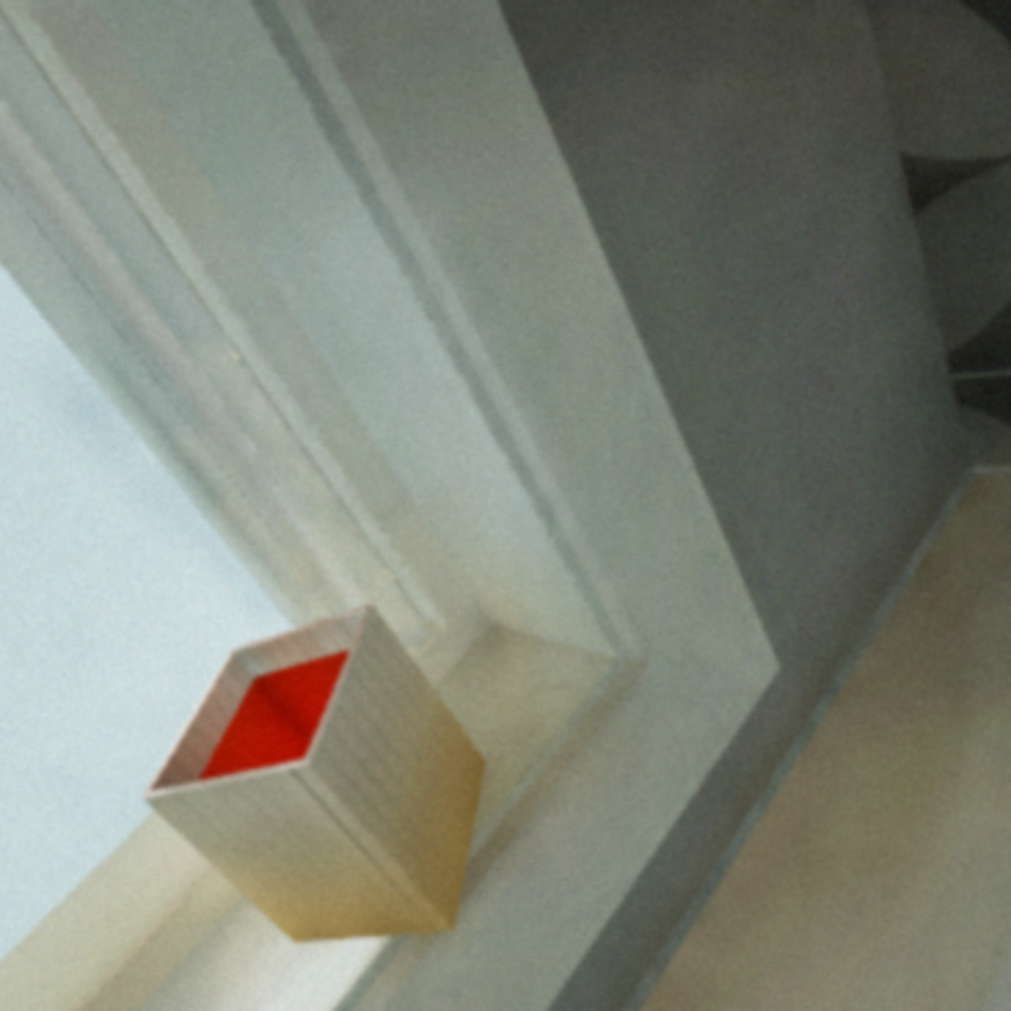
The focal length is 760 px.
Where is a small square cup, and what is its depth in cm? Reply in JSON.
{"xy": [279, 794], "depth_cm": 20.7}
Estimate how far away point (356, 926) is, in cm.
24.3
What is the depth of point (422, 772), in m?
0.24
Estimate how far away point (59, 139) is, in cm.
23.6
